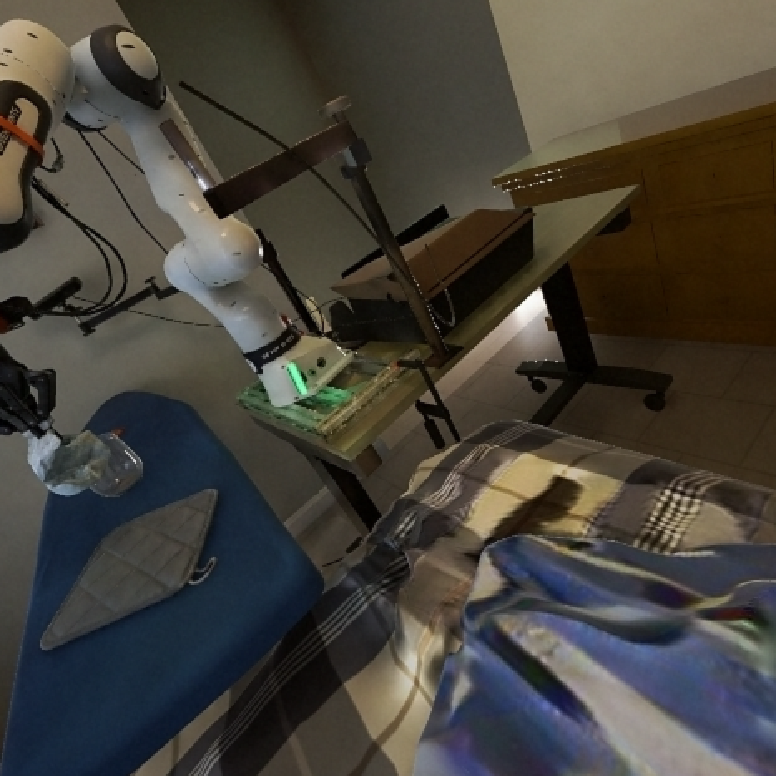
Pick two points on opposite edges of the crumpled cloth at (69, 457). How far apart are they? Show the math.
Physical size ≈ 8.7 cm
Edge pixels: (69, 434), (69, 494)
Apparent size = 494 − 434 = 60 px
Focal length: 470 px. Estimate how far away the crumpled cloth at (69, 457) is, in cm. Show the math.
Depth = focal length × physical size / apparent size = 470 × 8.7 / 60 = 68.1 cm
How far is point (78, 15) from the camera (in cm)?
135.6
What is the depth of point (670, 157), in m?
1.626
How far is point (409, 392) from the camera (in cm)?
93.7
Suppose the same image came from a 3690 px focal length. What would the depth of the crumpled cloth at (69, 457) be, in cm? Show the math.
Depth = focal length × physical size / apparent size = 3690 × 8.7 / 60 = 535.0 cm
